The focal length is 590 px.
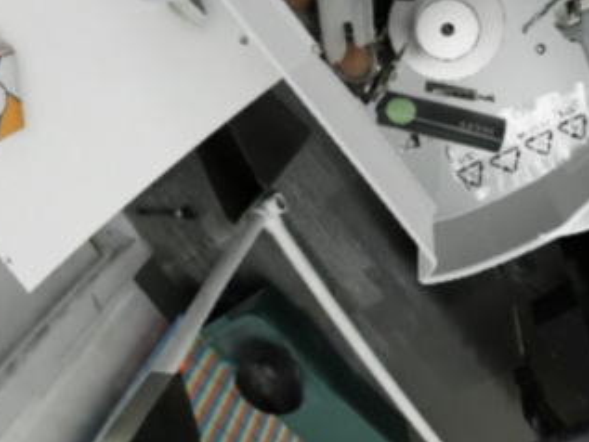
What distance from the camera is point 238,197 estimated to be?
1069mm

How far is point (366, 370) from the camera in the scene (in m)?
1.45

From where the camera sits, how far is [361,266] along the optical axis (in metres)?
1.31

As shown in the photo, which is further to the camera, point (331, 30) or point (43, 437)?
point (43, 437)

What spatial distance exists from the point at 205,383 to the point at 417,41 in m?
1.15

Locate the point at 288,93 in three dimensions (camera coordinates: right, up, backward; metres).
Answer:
(-0.015, 0.254, -1.182)

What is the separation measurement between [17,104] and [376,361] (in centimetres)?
113.9

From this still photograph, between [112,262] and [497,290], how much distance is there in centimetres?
88.6

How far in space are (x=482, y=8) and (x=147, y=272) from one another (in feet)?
4.28

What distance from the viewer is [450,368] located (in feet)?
4.55

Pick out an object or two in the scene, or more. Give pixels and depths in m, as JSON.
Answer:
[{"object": "battery", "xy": [411, 121], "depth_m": 0.217}, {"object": "metal pulley", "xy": [435, 23], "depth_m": 0.196}, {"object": "white clip", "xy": [333, 19], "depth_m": 0.203}]

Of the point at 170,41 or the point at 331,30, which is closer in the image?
the point at 331,30

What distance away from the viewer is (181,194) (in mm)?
1352

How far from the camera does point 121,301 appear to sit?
1.30 metres

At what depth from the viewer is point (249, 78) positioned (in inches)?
14.15

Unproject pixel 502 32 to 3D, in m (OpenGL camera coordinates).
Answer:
(0.074, 0.069, -0.198)

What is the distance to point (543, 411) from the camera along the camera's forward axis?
0.49 metres
